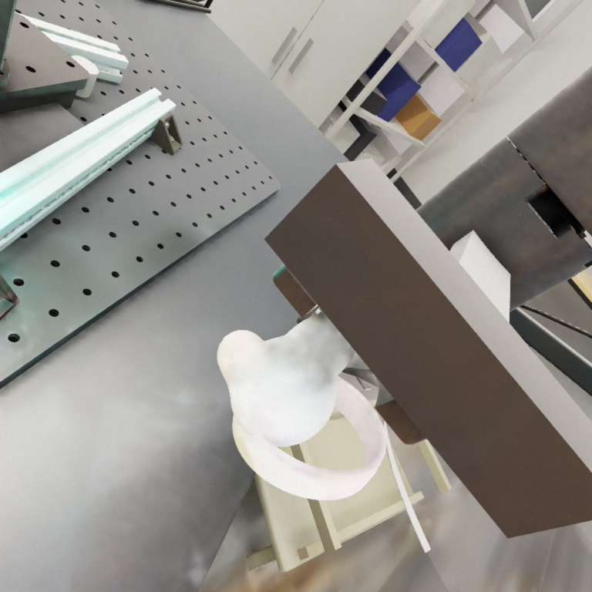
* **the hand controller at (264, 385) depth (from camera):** 17.4 cm
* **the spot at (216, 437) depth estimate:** 26.4 cm
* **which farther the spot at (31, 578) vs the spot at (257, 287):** The spot at (257, 287)
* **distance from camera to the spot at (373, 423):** 21.4 cm
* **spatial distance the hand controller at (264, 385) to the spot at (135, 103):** 30.8 cm
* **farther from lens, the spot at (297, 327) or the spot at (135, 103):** The spot at (135, 103)
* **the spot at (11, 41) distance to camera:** 28.2 cm
